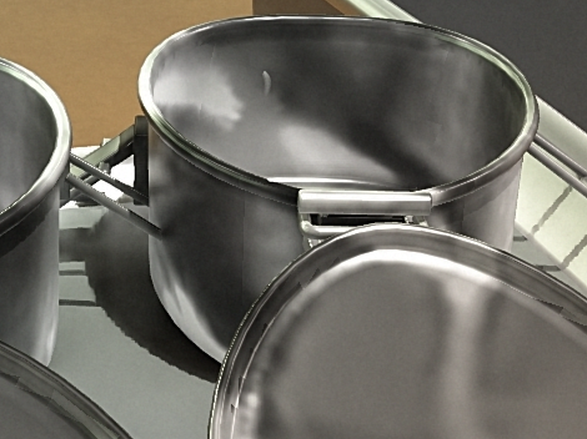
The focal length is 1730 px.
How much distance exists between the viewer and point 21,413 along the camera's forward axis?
1.217ft

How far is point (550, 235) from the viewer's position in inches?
22.49

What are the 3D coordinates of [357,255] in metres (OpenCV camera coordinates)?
(0.016, 0.009, 0.429)

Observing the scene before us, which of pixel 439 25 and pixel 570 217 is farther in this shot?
pixel 439 25

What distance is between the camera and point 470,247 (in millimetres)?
428

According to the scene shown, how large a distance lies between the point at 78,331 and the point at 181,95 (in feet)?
0.319

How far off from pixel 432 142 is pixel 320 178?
0.043 m

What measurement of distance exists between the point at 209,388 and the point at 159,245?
5.4 centimetres

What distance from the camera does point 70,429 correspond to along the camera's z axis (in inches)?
14.53

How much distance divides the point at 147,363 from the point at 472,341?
11.6cm

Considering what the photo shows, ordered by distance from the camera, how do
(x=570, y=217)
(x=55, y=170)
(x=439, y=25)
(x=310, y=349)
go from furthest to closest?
1. (x=439, y=25)
2. (x=570, y=217)
3. (x=55, y=170)
4. (x=310, y=349)

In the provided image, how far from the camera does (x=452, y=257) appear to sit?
43.1 cm

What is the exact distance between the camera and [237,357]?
0.395 metres

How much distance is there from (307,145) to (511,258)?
185 mm

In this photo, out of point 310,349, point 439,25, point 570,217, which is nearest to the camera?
point 310,349

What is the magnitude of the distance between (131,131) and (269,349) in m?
0.154

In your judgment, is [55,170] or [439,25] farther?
[439,25]

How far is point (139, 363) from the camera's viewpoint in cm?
49.2

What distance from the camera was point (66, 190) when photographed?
19.76 inches

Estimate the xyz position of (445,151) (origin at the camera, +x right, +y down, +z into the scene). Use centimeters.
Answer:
(5.1, -2.3, 58.5)

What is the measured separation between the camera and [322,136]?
23.60 inches

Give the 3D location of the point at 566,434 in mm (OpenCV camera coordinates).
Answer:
(62, 49, 393)
